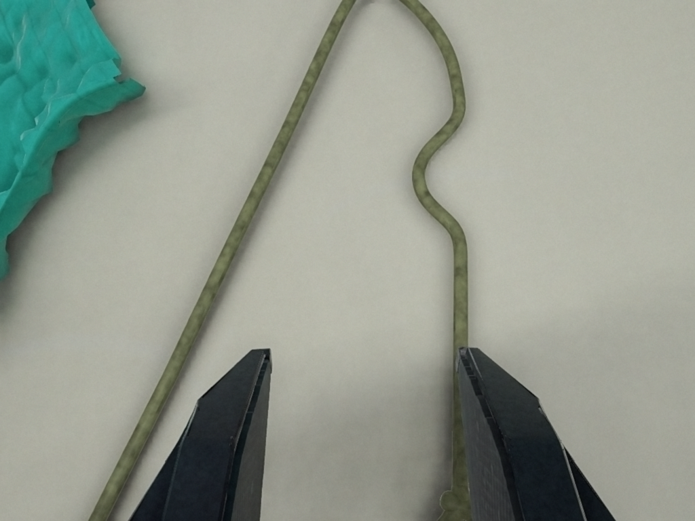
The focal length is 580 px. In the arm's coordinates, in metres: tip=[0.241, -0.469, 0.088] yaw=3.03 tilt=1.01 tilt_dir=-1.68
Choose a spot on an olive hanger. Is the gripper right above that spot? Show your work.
Olive hanger: pixel (311, 79)
Going straight down, the gripper lands at: (360, 398)
Offset right in the image: about -0.014 m
Offset up in the image: about 0.097 m
Image right, in the arm's axes = (cos(yaw), sin(yaw)) = (cos(3.03), sin(3.03)) = (-0.994, 0.111)
Image up, in the arm's axes = (-sin(yaw), cos(yaw)) = (-0.111, -0.994)
Move = offset right * image right + offset up * image up = -0.014 * (-0.994, 0.111) + 0.097 * (-0.111, -0.994) = (0.003, -0.098) m
New position = tip + move = (0.241, -0.469) + (0.003, -0.098) = (0.244, -0.567) m
Distance to move = sqrt(0.003^2 + (-0.098)^2) = 0.098 m
Lined up (within 0.02 m)? 0.098 >= 0.02, so no
